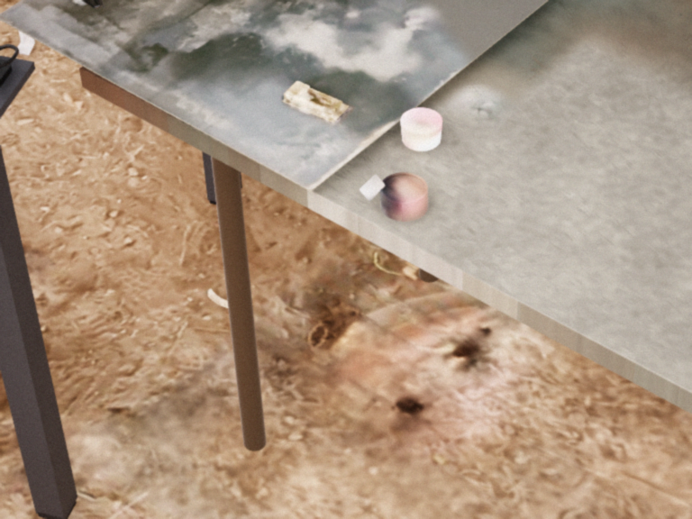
The spot at pixel column 312, row 130 is at a depth of 2.32 meters.
From the viewpoint of this photo, the spot at pixel column 126, row 25 is 2.49 meters away.
The image puts the short round container @ column 404, row 204 at a depth of 2.21 meters.
The short pale pink cylinder @ column 422, row 131 is at a depth of 2.30 meters.
The estimated depth of the spot at pixel column 320, row 10 from the camera is 2.50 meters.
